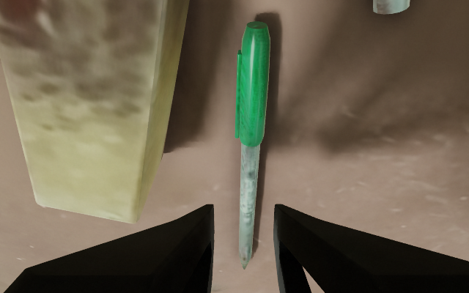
**In the left-right direction, how far is the pen at [248, 161] from the fingers?**
Right by 2 mm

**Could you estimate how far point [243, 133] is from the fingertips of the gripper?**
32 mm

**Give me the range from the camera to the pen at [248, 161].**
132 mm

**How close are the fingertips to point [242, 216], distance-wise?**
40 mm

